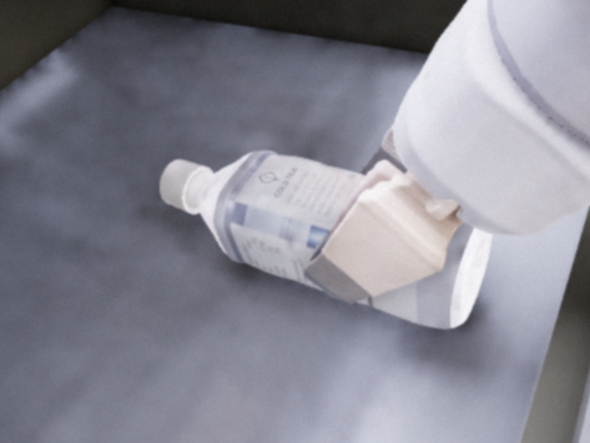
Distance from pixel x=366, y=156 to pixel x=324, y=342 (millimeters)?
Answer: Around 160 mm
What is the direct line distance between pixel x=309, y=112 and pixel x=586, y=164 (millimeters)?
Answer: Around 322 mm
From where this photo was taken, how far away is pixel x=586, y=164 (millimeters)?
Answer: Around 174 mm
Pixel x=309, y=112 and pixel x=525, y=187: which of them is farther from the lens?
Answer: Pixel x=309, y=112
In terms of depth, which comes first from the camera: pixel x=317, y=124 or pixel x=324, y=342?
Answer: Pixel x=324, y=342
